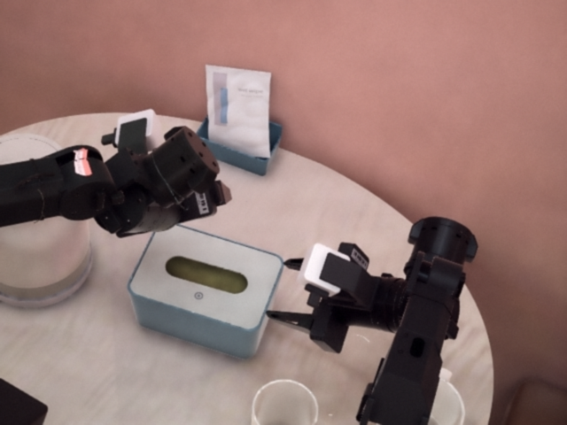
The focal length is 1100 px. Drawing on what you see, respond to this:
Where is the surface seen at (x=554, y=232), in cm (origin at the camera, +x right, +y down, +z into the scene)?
(35.9, 2.6, 145.4)

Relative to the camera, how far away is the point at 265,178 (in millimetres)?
1522

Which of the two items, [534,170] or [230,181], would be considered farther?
[230,181]

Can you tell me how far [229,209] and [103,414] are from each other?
34.3cm

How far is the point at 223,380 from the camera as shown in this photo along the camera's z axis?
132.5 centimetres

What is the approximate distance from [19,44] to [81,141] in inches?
8.29

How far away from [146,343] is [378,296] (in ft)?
1.125

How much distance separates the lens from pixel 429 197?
4.936ft

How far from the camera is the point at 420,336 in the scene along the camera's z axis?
979 mm

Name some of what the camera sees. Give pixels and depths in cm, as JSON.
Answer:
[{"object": "blue grey tissue box", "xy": [233, 342], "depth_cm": 130.4}, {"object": "white packet", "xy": [237, 106], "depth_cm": 148.5}]

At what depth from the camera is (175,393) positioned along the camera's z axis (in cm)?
130.9

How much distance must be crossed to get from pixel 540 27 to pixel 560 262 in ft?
1.297

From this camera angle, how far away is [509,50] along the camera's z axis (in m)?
1.263

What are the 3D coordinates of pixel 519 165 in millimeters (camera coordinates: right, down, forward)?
(300, -60, 1390)

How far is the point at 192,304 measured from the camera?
1.280m

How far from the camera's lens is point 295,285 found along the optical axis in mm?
1418

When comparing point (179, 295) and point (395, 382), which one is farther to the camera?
point (179, 295)

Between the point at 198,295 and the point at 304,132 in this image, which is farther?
the point at 304,132
